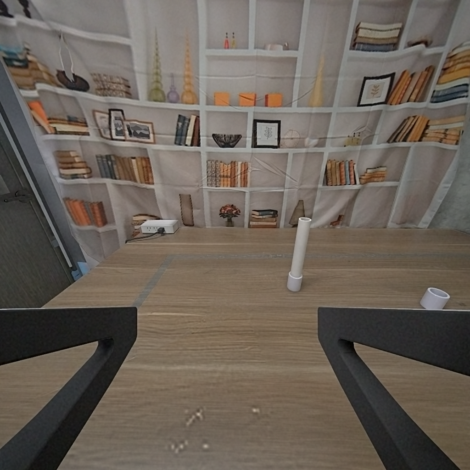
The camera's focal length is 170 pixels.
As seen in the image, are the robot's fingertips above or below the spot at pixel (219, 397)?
Above
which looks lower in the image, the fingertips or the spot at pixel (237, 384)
The spot at pixel (237, 384)
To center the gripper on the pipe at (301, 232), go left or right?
Right
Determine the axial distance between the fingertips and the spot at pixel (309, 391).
Approximately 0.179 m
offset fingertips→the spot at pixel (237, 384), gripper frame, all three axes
Right: 0.007 m, down: 0.187 m, forward: 0.187 m
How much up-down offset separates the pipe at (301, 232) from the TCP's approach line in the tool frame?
Up: 0.048 m
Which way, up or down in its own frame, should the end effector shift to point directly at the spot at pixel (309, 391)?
Down
